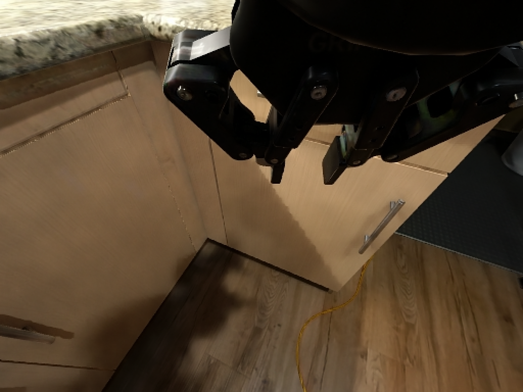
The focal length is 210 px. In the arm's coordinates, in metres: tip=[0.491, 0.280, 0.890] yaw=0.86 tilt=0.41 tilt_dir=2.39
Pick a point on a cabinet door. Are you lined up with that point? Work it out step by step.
Cabinet door: pixel (65, 206)
Spot straight below the gripper: (263, 336)
Error right in the picture ≈ -0.349 m
Error up in the picture ≈ 0.082 m
Picture right, in the arm's axes = (cos(yaw), sin(yaw)) = (cos(0.86), sin(0.86)) = (0.652, 0.758)
Picture up, in the arm's axes = (-sin(yaw), cos(yaw)) = (-0.758, 0.652)
Move = error right × picture right + error up × picture up = -0.349 × (0.652, 0.758) + 0.082 × (-0.758, 0.652) = (-0.290, -0.211) m
New position = tip + move = (0.491, 0.280) + (-0.290, -0.211) = (0.201, 0.069) m
Distance to move = √((-0.290)² + (-0.211)²) = 0.359 m
Lined up (within 0.02 m)? 0.359 ≥ 0.02, so no
